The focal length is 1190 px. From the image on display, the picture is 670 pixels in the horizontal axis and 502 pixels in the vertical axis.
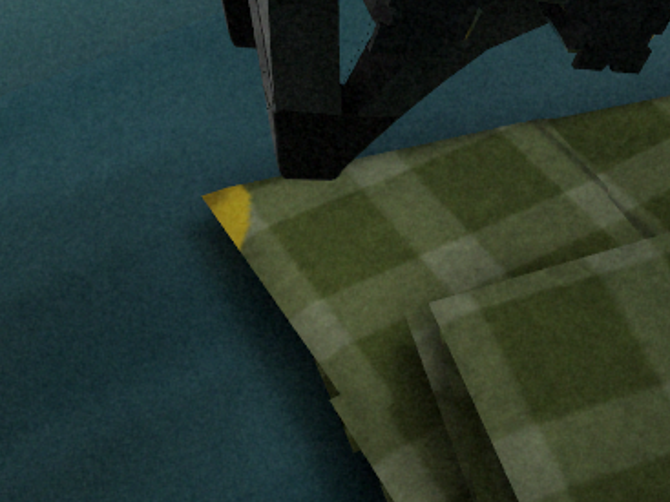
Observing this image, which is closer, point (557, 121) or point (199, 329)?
point (199, 329)

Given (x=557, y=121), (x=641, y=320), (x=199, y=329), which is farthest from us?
(x=557, y=121)

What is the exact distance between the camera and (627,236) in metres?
0.272

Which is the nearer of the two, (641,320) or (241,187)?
(641,320)

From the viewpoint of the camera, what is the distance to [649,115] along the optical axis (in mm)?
299

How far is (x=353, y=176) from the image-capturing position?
290 mm

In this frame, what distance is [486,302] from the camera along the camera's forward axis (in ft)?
0.768

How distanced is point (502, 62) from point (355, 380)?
5.00 inches

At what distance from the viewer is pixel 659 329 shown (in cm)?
22.8

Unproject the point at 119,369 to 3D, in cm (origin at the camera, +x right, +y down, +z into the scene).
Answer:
(-4.8, 2.6, 26.3)

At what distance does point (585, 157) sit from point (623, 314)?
7.1cm

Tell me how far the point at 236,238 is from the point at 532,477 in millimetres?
99

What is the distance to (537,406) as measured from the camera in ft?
0.720

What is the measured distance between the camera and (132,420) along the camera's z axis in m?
0.254

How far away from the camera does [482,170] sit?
11.39 inches

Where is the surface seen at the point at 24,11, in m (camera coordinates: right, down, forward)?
(-0.092, -0.071, 0.347)

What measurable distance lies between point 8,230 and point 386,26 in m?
0.160

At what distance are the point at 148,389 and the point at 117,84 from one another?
10.3 cm

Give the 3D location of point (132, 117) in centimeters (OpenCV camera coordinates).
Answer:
(-5.4, -3.6, 31.7)

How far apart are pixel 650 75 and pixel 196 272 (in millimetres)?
144

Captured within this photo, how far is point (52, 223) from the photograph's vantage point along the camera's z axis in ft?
0.953

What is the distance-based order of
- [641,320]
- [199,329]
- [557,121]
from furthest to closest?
[557,121], [199,329], [641,320]
